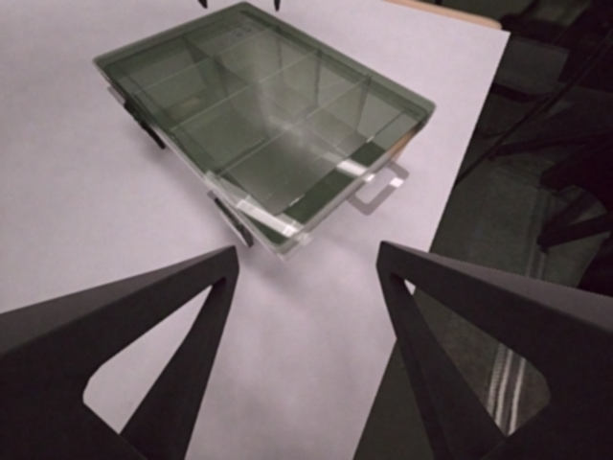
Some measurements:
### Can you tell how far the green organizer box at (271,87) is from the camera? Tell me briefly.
It's 12.7 cm away.

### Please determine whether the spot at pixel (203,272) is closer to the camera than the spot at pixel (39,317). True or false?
False

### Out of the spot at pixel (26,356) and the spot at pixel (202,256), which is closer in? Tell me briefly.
The spot at pixel (26,356) is the nearer one.

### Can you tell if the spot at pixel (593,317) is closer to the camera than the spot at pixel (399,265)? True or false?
True

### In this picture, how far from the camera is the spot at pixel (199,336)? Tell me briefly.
6.6 cm or so.

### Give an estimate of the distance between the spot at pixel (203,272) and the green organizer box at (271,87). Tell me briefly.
12.4 cm

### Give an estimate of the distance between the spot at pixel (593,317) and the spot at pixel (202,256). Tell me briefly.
It comes to 8.1 cm.

